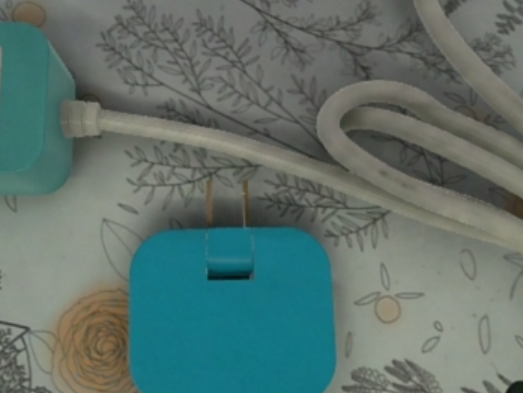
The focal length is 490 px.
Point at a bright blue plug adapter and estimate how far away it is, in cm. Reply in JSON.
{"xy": [170, 322], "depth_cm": 15.6}
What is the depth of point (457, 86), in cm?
18.6
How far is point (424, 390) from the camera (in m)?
0.169
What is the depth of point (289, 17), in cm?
19.0
